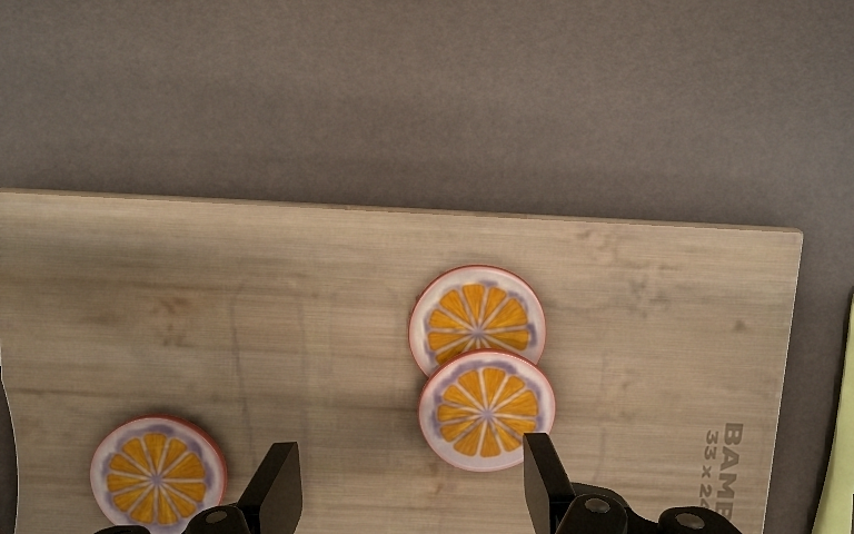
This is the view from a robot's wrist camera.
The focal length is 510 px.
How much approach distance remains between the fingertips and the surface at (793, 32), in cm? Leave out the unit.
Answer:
6.9
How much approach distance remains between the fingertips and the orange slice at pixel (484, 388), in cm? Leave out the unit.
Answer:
4.2
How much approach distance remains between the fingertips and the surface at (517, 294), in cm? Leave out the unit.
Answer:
4.6
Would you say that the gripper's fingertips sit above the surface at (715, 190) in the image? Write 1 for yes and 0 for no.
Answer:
0
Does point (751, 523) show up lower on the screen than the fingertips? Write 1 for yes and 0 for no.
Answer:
1
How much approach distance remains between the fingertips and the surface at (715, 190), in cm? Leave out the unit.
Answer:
7.0
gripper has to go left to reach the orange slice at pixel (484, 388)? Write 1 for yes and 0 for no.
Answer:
0
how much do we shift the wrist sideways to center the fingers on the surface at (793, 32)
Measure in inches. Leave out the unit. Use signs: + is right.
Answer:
6.2
